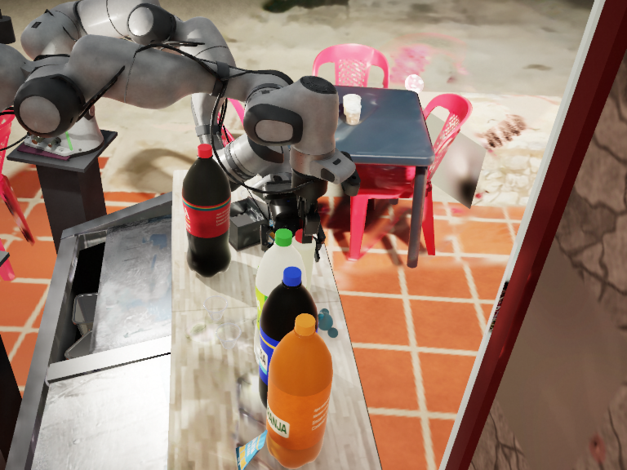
Input: How far back from the lens is the dark cola bottle near x=207, y=200?
a. 1.33 m
b. 0.46 m
c. 0.79 m
d. 0.27 m
Output: a.
Input: How far back from the lens is point x=106, y=354?
a. 2.61 m
b. 1.47 m
Output: b.
Input: How far back from the lens is the orange soda bottle near x=300, y=441?
a. 1.04 m
b. 4.03 m
c. 2.05 m
Output: a.
